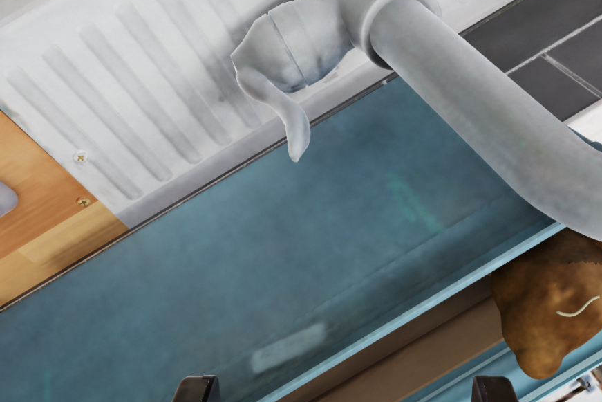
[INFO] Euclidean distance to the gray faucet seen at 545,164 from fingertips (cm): 6.9
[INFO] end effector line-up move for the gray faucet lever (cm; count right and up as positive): -2.5, +5.6
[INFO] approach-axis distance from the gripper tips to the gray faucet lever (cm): 12.3
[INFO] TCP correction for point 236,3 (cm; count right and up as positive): -5.2, +7.3
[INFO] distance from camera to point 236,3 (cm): 26.4
